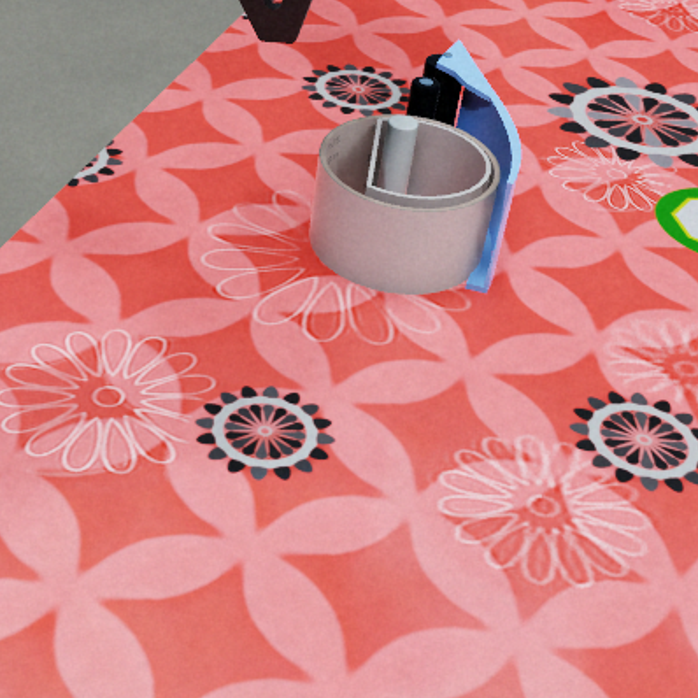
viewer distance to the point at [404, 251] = 54.5cm
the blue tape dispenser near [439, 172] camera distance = 60.1cm
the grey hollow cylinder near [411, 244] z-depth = 54.2cm
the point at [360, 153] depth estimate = 59.8cm
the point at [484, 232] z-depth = 56.7cm
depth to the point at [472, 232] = 55.3cm
